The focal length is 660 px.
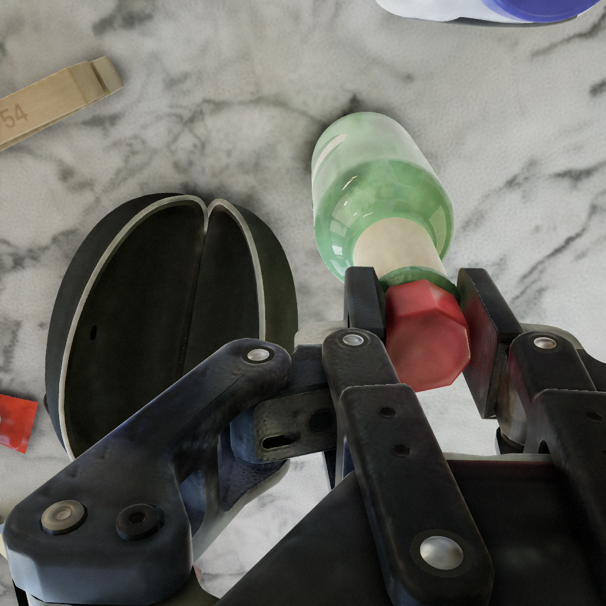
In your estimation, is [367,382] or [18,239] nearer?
[367,382]

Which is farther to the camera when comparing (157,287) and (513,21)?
(157,287)

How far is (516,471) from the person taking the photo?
0.097m

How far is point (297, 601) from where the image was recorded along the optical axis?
76 millimetres

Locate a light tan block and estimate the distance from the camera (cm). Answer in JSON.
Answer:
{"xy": [22, 120], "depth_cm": 25.7}

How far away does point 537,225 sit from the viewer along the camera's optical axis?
32.6 cm

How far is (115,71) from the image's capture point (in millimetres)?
292

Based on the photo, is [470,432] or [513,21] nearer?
[513,21]

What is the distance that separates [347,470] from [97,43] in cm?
25.2

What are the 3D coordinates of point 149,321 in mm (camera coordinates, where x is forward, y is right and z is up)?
(346, -80, -9)

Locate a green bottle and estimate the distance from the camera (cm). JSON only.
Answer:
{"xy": [351, 164], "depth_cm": 22.5}

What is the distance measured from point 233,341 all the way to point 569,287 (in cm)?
26.3

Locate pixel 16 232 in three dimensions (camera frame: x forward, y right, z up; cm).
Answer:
(33.0, -14.3, 3.5)

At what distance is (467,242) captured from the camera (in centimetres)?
33.1

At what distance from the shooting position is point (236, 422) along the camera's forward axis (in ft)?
0.406

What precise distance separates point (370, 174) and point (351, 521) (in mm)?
146

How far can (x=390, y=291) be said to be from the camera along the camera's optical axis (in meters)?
0.162

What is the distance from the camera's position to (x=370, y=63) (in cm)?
29.4

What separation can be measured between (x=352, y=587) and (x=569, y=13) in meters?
0.145
